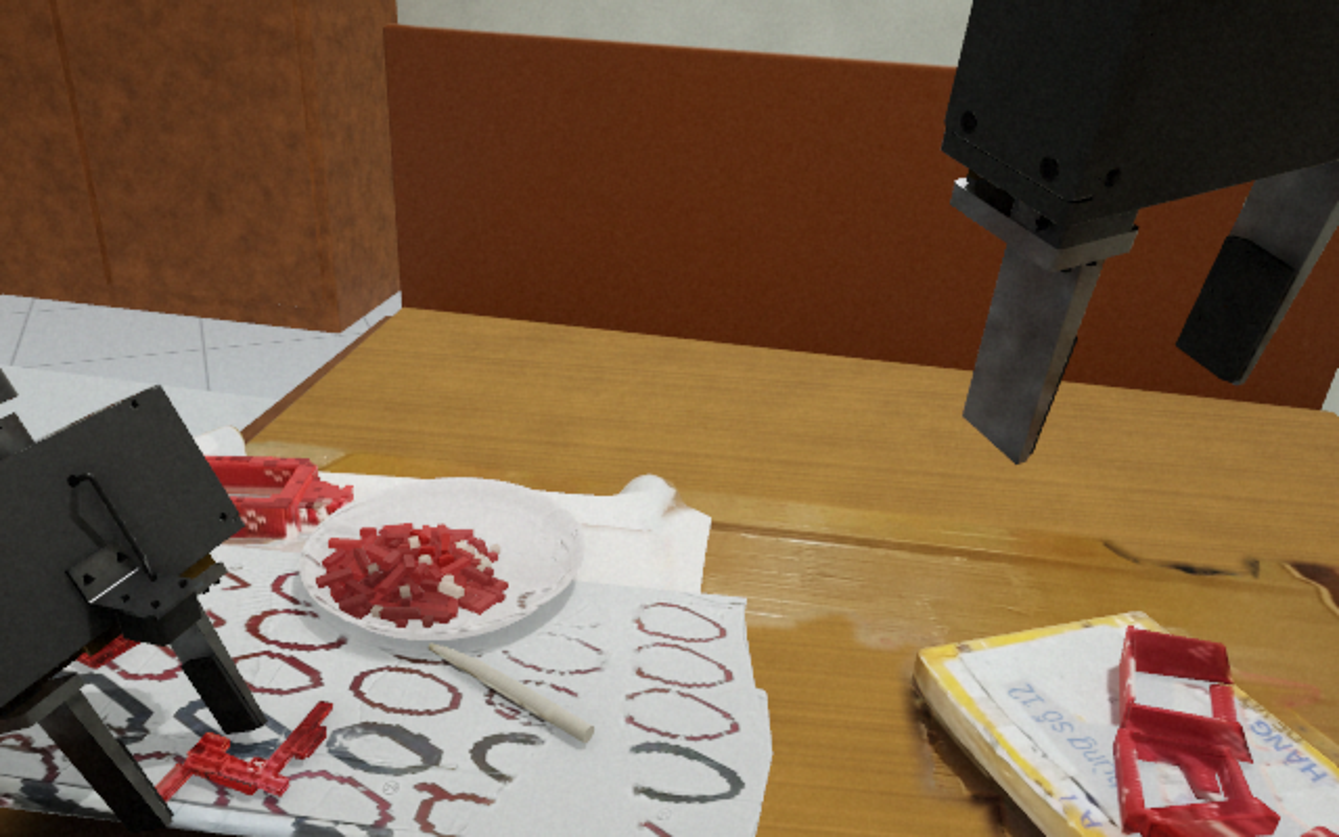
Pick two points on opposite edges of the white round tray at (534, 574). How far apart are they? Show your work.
Real span ≈ 17.9 cm
Opposite edges: (301, 558), (583, 558)
Span in pixels = 583 − 301 = 282 px
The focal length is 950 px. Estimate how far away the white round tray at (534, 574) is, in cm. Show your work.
Depth = focal length × real span / span in pixels = 950 × 17.9 / 282 = 60.3 cm
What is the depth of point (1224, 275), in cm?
30.7
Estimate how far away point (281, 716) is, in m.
0.494
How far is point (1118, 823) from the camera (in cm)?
71.7
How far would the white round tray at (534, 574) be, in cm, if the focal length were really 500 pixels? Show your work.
Depth = focal length × real span / span in pixels = 500 × 17.9 / 282 = 31.7 cm
